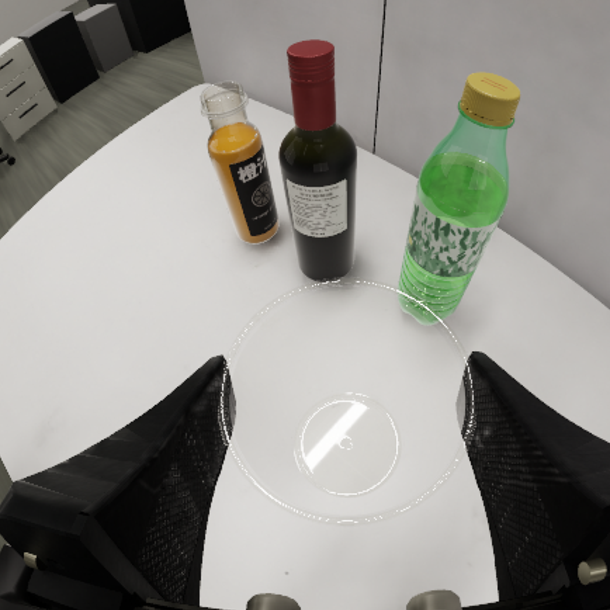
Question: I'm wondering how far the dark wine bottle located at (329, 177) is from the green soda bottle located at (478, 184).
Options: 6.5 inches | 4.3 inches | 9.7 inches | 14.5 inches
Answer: 4.3 inches

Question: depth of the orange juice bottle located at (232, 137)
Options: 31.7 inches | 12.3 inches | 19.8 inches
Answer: 12.3 inches

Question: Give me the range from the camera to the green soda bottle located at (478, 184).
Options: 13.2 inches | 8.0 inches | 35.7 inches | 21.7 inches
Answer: 8.0 inches

